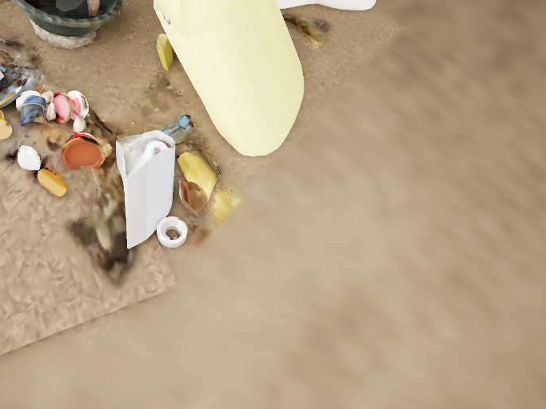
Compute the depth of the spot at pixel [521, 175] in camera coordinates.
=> 1.88 m.
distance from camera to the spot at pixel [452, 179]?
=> 1.83 m.
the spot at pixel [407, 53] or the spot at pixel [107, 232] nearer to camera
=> The spot at pixel [107, 232].
